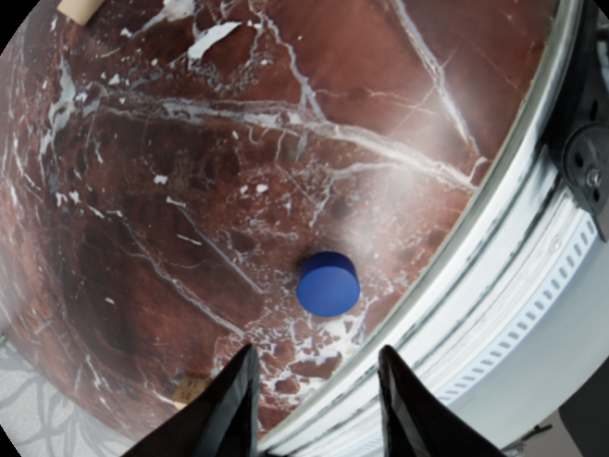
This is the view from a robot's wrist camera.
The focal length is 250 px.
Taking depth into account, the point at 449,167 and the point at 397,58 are 5.6cm apart.
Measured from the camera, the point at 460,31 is 7.9cm away.
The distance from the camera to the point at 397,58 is 8.9cm.
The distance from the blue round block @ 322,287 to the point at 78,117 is 17.9cm.
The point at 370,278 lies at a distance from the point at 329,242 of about 3.1cm.
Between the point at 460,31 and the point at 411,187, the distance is 8.6cm.
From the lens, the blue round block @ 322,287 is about 11.5cm away.
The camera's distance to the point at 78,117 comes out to 10.2cm.
